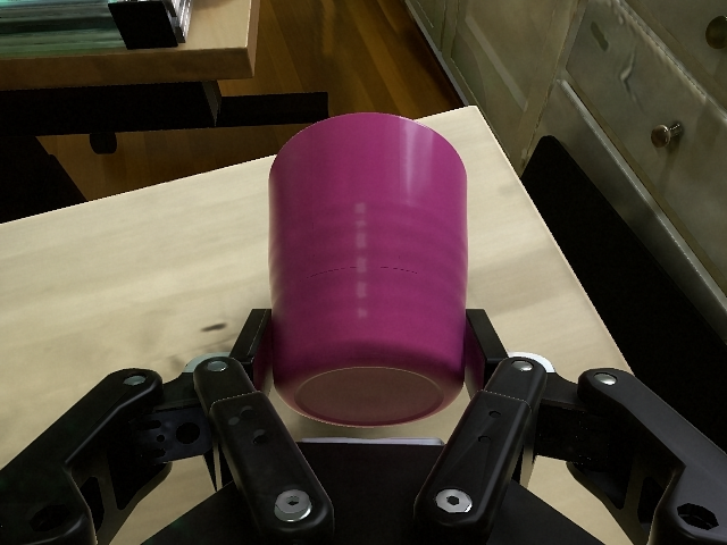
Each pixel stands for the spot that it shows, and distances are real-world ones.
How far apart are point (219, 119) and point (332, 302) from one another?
1.352 metres

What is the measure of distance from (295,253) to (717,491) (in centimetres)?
11.6

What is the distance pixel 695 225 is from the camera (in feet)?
2.272

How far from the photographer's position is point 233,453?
10.2 centimetres

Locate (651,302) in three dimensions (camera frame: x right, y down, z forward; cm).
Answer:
(36.2, 3.8, 71.2)

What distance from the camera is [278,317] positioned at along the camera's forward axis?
0.168 metres

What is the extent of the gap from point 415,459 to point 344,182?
0.297 feet

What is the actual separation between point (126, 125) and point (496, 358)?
469 millimetres

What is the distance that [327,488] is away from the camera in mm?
101

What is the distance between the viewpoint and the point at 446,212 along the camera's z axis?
178 mm

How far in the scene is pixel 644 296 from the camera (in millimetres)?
720

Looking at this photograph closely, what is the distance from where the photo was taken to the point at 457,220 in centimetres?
18.2

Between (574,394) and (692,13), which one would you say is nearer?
(574,394)

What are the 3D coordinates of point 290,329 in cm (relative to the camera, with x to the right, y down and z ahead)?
(-2.1, 1.6, 16.0)

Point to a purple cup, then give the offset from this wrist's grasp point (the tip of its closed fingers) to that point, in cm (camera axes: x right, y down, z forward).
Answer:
[341,270], offset (-0.8, -1.9, -3.2)

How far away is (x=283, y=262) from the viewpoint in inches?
6.80

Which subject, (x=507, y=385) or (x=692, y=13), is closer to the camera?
(x=507, y=385)

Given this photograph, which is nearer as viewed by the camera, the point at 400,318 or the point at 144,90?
the point at 400,318
